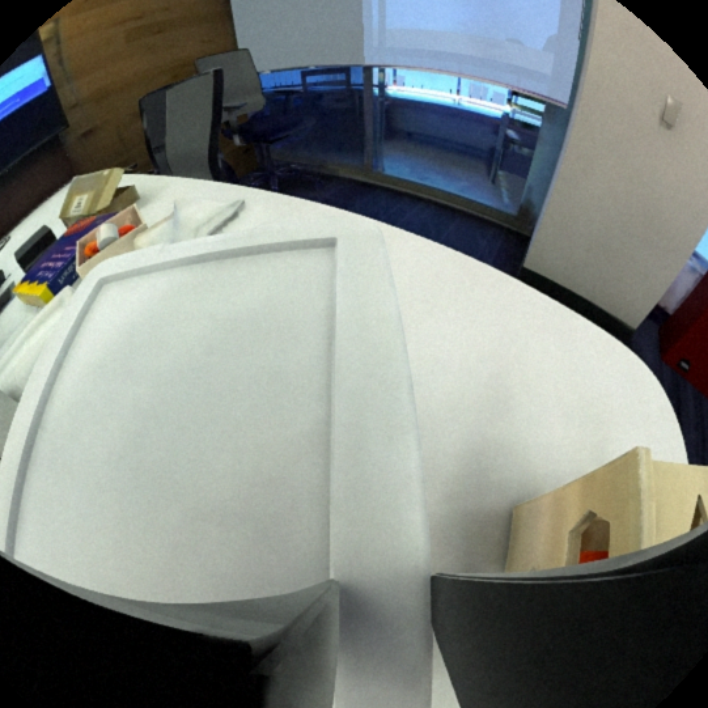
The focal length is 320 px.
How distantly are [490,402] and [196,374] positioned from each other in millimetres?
243

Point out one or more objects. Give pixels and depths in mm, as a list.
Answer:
- chair [266, 135]: 1476 mm
- red bin [694, 339]: 953 mm

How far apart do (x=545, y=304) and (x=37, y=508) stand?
474 millimetres

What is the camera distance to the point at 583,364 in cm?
28.7

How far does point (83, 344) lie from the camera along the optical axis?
0.126 metres

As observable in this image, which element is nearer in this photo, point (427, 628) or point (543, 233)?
point (427, 628)

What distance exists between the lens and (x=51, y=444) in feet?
0.306

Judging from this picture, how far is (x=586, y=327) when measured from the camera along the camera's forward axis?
1.041ft

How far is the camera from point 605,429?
242 millimetres

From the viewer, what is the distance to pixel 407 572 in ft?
0.220

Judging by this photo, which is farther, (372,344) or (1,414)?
(1,414)

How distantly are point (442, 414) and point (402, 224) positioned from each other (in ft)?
5.640

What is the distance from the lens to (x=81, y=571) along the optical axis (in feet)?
0.211

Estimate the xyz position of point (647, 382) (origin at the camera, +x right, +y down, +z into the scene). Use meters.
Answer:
(0.360, 0.029, 0.269)

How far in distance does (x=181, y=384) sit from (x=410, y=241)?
0.368 meters

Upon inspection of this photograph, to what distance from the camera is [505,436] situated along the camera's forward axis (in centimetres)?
24.7

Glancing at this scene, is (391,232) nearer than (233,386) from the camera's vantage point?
No

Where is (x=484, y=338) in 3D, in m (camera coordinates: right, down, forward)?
(0.135, -0.017, 0.308)
